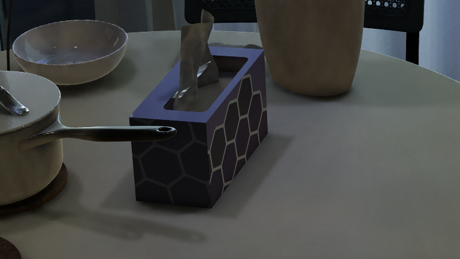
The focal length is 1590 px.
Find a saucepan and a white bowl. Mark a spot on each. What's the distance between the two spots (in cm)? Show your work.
Saucepan: at (42, 160), depth ≈ 205.9 cm
White bowl: at (61, 42), depth ≈ 252.0 cm
Gap in the image plane ≈ 17.9 cm
Depth gap = 252.0 − 205.9 = 46.1 cm
Total distance = √(gap in the image plane² + depth gap²) = √(17.9² + 46.1²) = 49.5 cm
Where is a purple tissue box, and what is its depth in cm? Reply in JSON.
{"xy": [214, 133], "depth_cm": 203.6}
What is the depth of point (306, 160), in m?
2.16
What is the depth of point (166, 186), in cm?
206.2
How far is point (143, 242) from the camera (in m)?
1.99
